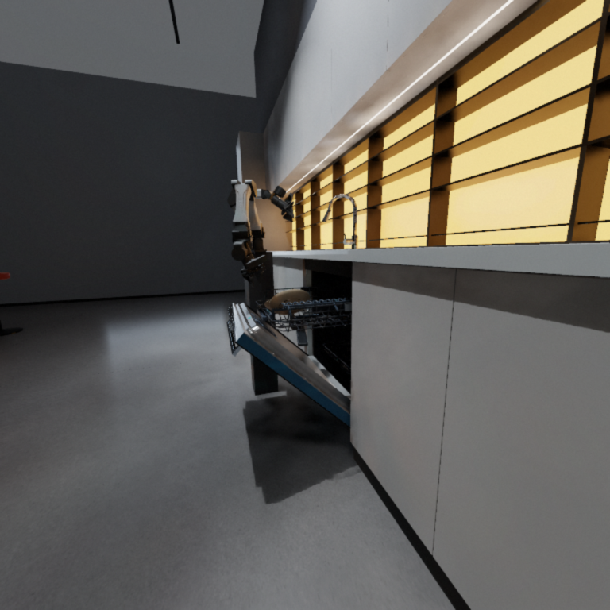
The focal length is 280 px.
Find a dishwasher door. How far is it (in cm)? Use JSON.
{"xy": [333, 399], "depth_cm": 108.4}
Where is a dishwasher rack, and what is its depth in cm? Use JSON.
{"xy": [299, 322], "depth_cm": 125.3}
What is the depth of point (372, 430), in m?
0.937
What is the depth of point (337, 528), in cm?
85.2
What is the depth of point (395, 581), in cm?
71.4
